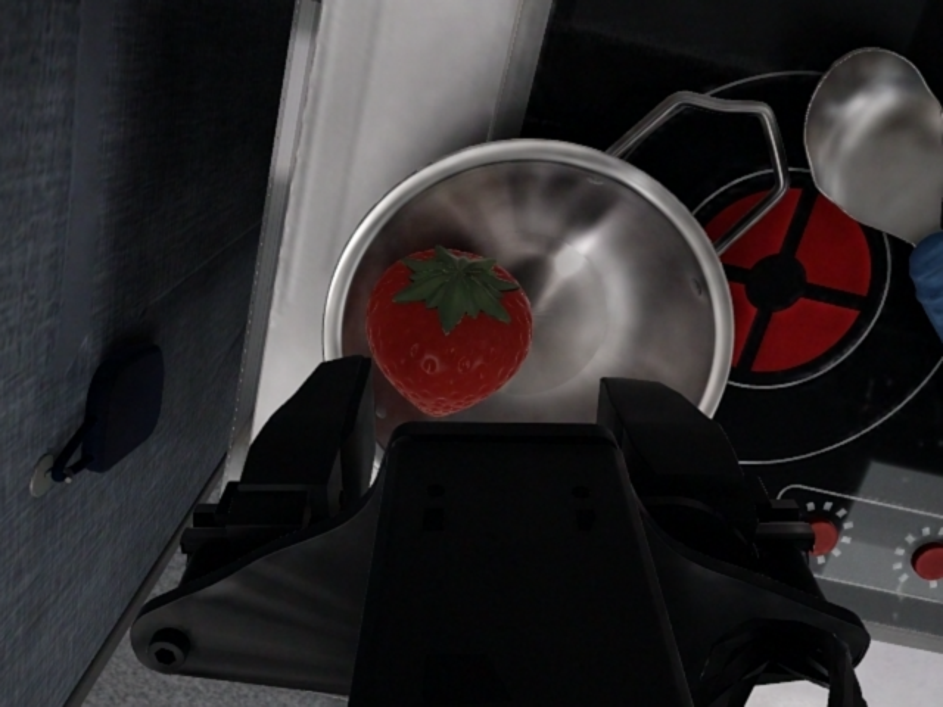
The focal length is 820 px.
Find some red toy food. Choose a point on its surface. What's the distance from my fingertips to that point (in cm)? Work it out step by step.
Where the fingertips would meet: pixel (489, 413), depth ≈ 17.4 cm
Red toy food: pixel (467, 315), depth ≈ 18.8 cm
Forward = object depth - fingertip depth = 18.8 - 17.4 = 1.4 cm
Right of the fingertips ≈ -0.5 cm
Down from the fingertips ≈ -2.1 cm
Straight-line distance = √(forward² + right² + down²) = √(1.4² + (-0.5)² + (-2.1)²) = 2.6 cm
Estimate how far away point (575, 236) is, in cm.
21.5
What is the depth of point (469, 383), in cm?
18.9
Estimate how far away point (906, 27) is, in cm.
19.9
